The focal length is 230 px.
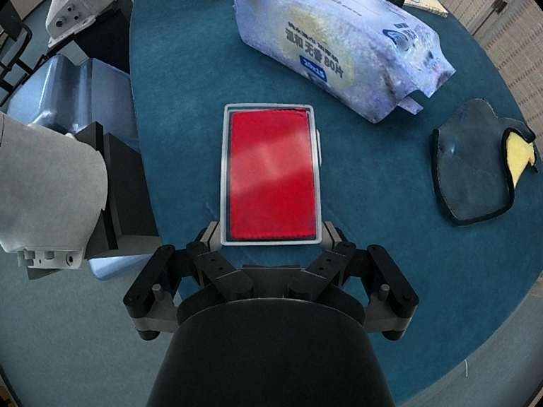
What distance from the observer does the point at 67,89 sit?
272 millimetres

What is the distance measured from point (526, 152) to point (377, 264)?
39.1cm

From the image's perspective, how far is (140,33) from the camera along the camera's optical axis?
26.9 cm

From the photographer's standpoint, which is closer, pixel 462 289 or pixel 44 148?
pixel 44 148

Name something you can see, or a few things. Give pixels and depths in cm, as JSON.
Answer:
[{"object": "light blue wipes pack", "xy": [380, 44], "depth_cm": 14.4}]

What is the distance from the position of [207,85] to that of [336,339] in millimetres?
283

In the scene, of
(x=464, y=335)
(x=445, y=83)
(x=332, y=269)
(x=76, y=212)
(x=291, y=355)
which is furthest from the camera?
(x=445, y=83)

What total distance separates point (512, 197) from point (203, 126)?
436 mm

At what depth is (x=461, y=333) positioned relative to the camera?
7.80 inches

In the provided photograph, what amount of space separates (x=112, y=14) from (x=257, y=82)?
1.398 ft

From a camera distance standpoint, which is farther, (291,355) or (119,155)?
(119,155)

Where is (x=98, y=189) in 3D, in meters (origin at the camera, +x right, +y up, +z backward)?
(-0.192, 0.016, -0.204)

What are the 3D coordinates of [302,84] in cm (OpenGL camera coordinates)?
(3.8, 14.2, -24.7)

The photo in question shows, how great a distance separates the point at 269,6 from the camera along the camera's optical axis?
0.573ft

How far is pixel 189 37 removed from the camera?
10.33 inches

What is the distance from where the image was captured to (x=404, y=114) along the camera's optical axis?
24.2 cm

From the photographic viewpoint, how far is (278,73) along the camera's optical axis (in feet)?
0.818

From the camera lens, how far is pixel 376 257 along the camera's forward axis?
0.397 ft
